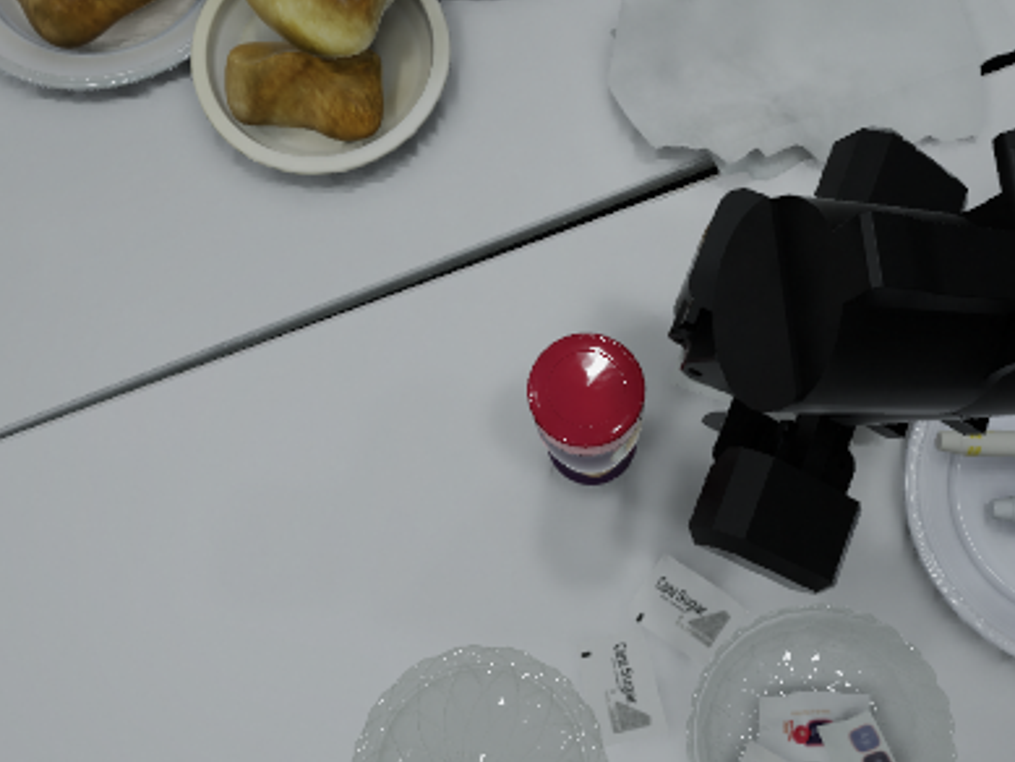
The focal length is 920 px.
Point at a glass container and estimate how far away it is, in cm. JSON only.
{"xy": [802, 656], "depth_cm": 47.5}
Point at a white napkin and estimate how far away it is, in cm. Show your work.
Position in the image: (846, 37)
Edges: (626, 116), (999, 6)
Size in pixels = √((999 − 626)² + (116 − 6)²) = 389 px
Actual size ≈ 23.4 cm
Distance from the camera = focal length × actual size ÷ size in pixels = 920 × 23.4 ÷ 389 = 55.3 cm
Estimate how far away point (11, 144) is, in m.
0.532
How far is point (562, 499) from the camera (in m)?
0.496
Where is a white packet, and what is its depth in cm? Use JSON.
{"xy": [784, 737], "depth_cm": 46.8}
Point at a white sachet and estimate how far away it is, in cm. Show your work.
Position in the image: (619, 711)
Edges: (608, 637), (633, 740)
Size in pixels = √((633 − 608)² + (740 − 637)²) = 106 px
Actual size ≈ 5.4 cm
Distance from the camera = focal length × actual size ÷ size in pixels = 920 × 5.4 ÷ 106 = 46.9 cm
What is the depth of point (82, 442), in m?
0.501
